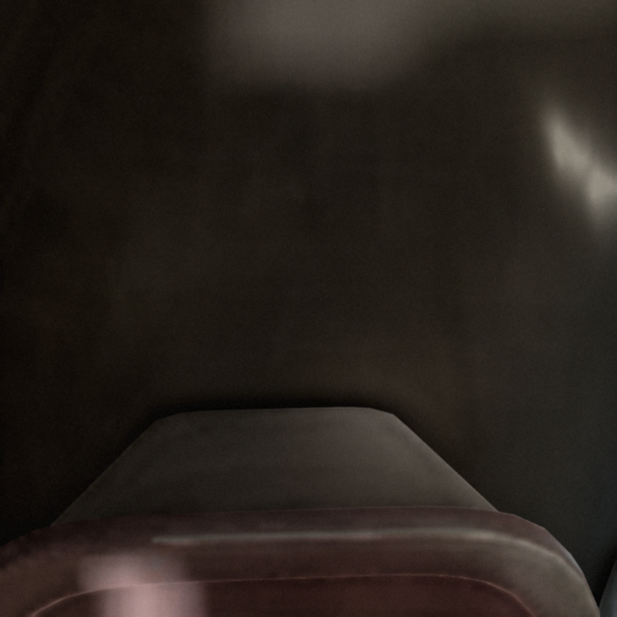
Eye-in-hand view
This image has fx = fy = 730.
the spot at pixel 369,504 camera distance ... 8.4cm
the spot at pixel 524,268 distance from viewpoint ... 12.6cm
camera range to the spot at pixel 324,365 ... 12.9cm
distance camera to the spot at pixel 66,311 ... 12.4cm
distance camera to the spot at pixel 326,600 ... 7.6cm
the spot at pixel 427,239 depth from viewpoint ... 12.3cm
